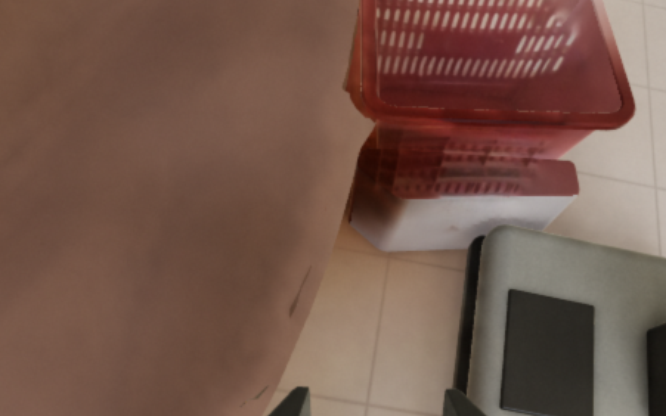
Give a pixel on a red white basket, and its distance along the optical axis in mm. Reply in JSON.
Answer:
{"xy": [445, 214], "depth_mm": 942}

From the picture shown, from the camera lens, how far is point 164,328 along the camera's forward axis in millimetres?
184

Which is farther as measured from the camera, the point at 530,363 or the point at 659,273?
the point at 659,273

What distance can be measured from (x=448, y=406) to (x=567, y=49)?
3.732 feet

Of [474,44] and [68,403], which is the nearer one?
[68,403]

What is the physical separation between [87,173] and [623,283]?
0.91m

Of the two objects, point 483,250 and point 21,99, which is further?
point 483,250

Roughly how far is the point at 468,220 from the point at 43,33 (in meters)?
0.84

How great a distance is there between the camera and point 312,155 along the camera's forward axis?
22.1 centimetres

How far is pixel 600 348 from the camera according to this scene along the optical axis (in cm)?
81.5

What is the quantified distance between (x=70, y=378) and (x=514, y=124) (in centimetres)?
78.4

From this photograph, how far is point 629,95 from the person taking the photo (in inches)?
34.63

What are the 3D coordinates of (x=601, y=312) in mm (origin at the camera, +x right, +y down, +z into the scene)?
(456, 176, 845)

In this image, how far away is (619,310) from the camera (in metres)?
0.85

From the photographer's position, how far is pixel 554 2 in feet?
3.54

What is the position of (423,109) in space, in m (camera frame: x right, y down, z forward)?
(0.143, -0.150, 0.834)

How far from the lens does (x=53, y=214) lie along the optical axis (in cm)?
19.3

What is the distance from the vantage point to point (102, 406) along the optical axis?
0.564 ft
